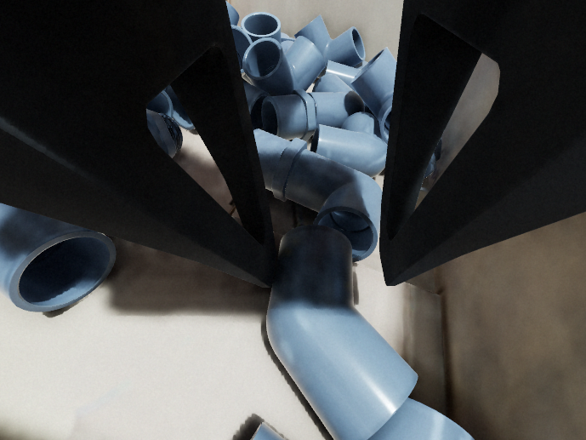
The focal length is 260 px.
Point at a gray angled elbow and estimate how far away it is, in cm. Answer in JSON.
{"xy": [339, 345], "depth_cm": 6.1}
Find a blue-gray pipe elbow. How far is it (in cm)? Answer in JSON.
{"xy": [282, 66], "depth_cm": 15.1}
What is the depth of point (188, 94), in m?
0.061
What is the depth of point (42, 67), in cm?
2.1
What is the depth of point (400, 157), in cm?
6.3
